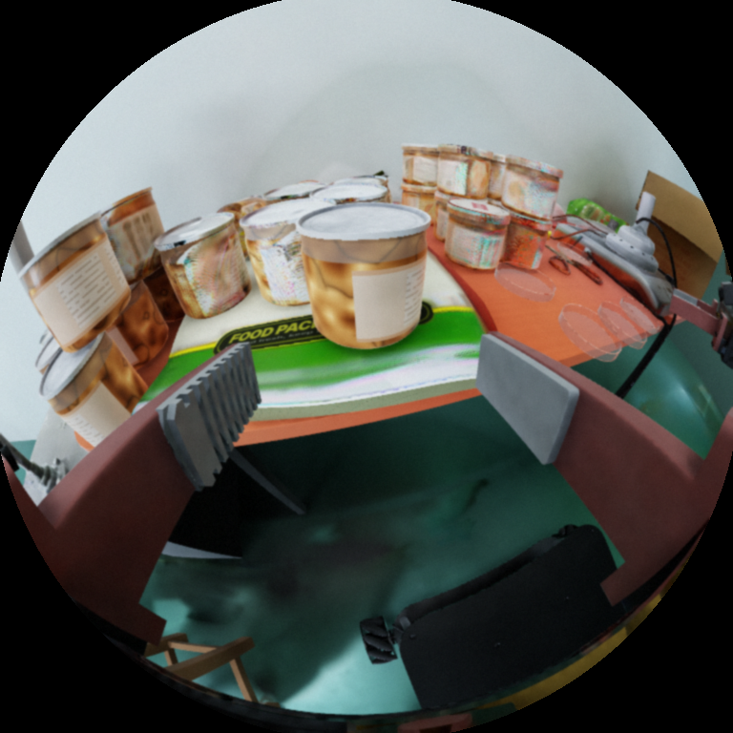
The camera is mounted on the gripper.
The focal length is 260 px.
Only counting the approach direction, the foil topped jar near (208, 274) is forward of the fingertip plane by 13.5cm.
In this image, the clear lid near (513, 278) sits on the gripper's right.
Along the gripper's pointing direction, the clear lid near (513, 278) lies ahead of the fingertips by 24.3cm.
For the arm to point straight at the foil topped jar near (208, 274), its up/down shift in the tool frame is 3.5cm up.
